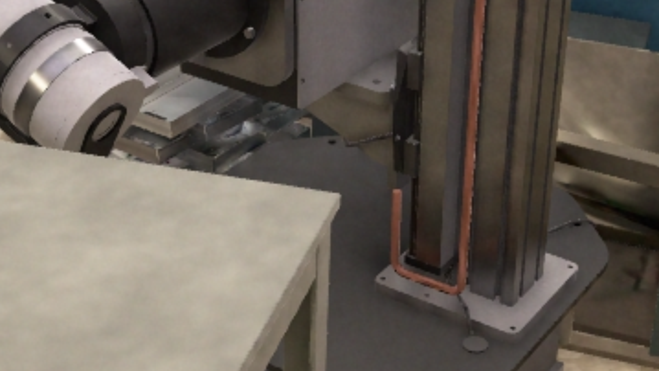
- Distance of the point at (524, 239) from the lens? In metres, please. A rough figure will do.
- It's 1.45 m away.
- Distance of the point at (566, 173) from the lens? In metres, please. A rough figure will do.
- It's 2.19 m away.
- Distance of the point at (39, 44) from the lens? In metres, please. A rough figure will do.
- It's 1.10 m away.
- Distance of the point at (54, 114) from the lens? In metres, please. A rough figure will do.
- It's 1.09 m away.
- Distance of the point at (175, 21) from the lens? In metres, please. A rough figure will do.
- It's 1.19 m away.
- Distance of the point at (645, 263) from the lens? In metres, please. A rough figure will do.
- It's 2.13 m away.
